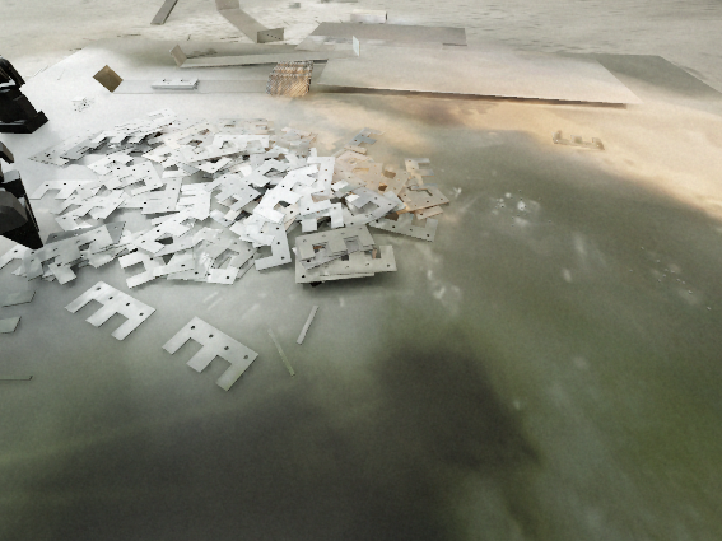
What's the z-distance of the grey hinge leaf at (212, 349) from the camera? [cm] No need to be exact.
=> 40
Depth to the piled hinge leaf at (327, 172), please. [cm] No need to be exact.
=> 58
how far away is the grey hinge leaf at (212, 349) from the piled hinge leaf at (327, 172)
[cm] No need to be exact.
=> 34
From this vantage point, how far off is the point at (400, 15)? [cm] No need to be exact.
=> 141
